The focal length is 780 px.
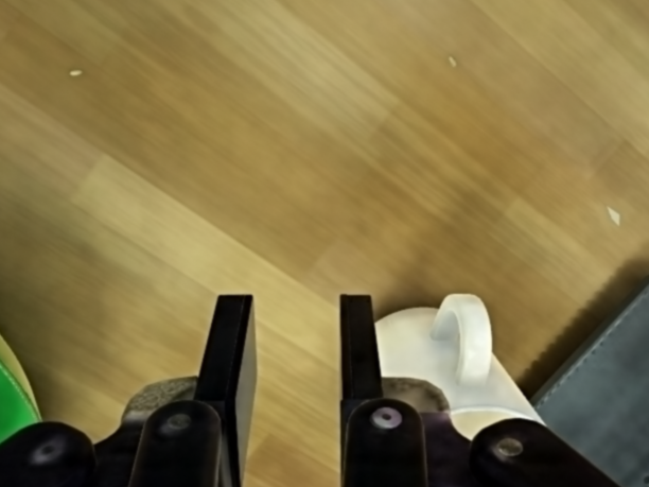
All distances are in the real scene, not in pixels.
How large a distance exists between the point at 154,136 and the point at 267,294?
80 mm

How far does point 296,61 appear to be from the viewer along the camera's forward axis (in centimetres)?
29.0

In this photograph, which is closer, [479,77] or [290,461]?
[479,77]

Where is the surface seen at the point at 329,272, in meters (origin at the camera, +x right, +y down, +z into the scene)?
(0.002, 0.012, 0.325)

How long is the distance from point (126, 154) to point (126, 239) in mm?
35

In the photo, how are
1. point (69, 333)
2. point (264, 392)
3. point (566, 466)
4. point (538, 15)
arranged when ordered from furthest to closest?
point (264, 392), point (69, 333), point (538, 15), point (566, 466)

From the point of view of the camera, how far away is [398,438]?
118 mm

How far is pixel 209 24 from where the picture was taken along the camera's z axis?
281mm

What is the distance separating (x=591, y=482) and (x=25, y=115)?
0.24 meters

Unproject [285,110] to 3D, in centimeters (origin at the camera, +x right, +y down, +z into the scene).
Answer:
(-1.5, -5.1, 29.7)

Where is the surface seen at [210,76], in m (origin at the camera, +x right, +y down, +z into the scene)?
(-0.042, -0.062, 0.289)

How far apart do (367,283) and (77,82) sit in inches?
5.49

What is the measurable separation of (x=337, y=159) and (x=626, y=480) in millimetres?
203

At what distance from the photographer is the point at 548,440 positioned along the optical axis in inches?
4.59

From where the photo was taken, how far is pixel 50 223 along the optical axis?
0.30m

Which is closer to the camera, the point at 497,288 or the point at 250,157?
the point at 250,157

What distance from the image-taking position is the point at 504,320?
13.55 inches

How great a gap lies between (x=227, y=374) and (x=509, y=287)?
0.22 meters

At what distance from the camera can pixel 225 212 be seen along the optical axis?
0.31m

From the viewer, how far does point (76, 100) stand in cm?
28.6

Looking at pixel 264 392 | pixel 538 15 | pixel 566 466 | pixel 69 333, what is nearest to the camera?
pixel 566 466

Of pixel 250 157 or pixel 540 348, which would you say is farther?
pixel 540 348

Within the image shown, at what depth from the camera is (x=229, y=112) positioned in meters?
0.29
